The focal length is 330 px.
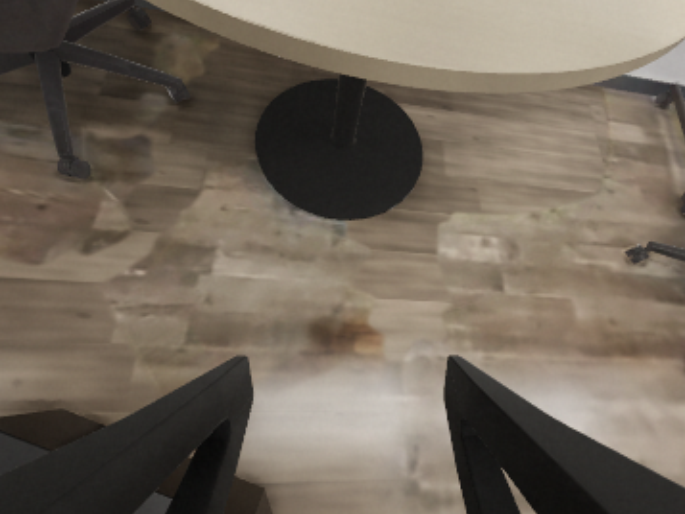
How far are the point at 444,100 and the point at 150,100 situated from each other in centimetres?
103.9

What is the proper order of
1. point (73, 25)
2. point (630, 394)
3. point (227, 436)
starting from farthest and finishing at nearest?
point (73, 25)
point (630, 394)
point (227, 436)

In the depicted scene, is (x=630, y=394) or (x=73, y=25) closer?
(x=630, y=394)

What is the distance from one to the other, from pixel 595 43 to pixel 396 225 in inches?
29.42

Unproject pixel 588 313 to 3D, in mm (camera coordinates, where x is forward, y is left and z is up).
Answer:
(1003, -803, -185)

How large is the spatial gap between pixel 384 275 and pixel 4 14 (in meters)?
0.94

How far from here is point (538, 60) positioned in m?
0.29

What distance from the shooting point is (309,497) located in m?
0.77

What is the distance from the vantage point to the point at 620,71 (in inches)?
12.59

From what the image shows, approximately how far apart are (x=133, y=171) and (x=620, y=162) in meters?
1.77

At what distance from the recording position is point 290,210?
1.02m

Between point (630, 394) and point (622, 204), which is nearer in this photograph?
point (630, 394)

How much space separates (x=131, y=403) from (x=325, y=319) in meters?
0.49

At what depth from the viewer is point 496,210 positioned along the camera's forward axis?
3.616 ft

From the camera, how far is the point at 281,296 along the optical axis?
0.93 metres

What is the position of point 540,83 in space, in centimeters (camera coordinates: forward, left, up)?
(29.6, -18.9, 16.4)

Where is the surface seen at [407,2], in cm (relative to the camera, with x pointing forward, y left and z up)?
(29.3, -6.1, 23.1)

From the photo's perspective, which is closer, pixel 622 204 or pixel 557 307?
pixel 557 307

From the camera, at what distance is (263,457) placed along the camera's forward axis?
0.79 metres

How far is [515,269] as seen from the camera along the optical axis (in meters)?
1.03

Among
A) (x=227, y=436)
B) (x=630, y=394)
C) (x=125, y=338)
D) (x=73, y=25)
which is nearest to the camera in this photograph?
(x=227, y=436)

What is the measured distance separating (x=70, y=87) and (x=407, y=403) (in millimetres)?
1407

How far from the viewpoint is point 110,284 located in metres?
0.89
